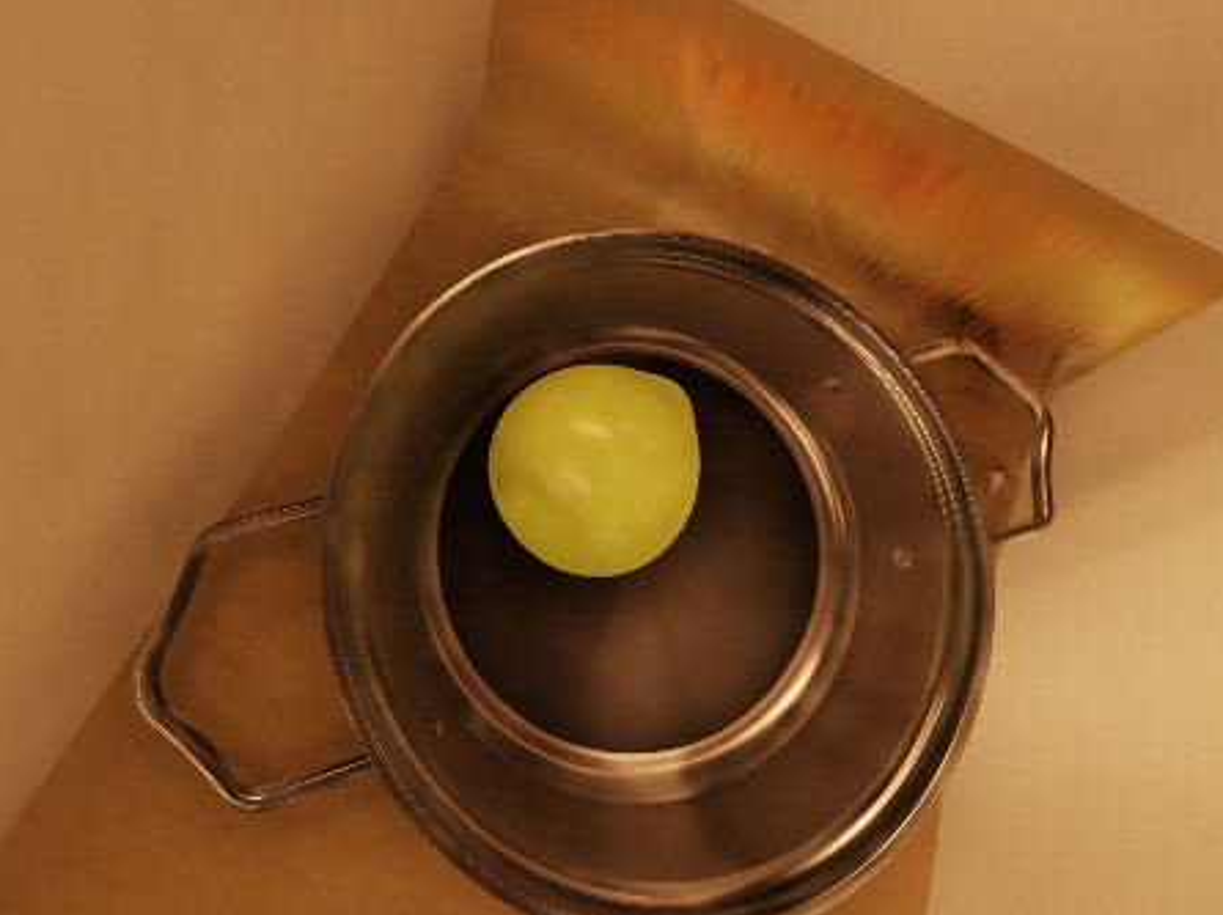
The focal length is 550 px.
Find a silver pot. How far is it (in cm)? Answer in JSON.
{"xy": [578, 721], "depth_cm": 9.8}
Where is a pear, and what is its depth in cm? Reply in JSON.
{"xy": [578, 476], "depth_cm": 7.5}
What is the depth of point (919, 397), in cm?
9.1
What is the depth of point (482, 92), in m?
0.123
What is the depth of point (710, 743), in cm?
10.0
